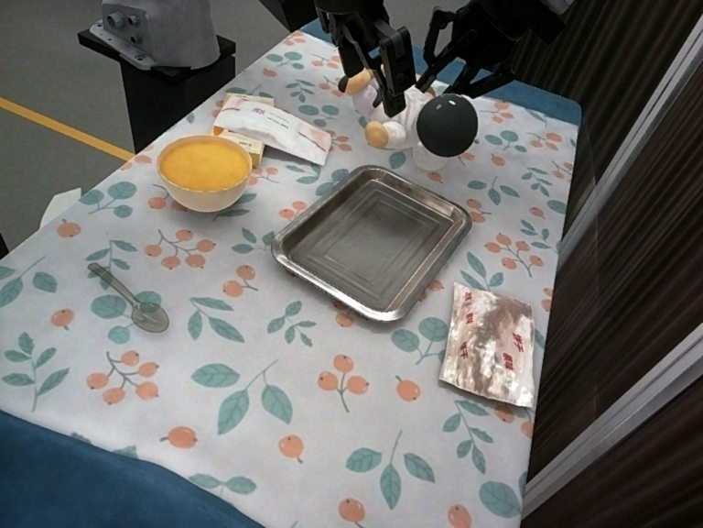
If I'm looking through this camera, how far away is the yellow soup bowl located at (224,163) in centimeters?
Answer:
about 67.5 centimeters
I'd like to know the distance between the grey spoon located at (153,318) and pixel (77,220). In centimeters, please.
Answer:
about 17.8 centimeters
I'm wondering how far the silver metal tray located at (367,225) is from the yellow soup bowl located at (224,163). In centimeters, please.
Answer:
about 20.3 centimeters
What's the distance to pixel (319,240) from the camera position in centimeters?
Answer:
about 67.1 centimeters
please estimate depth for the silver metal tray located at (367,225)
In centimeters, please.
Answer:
about 70.6 centimeters
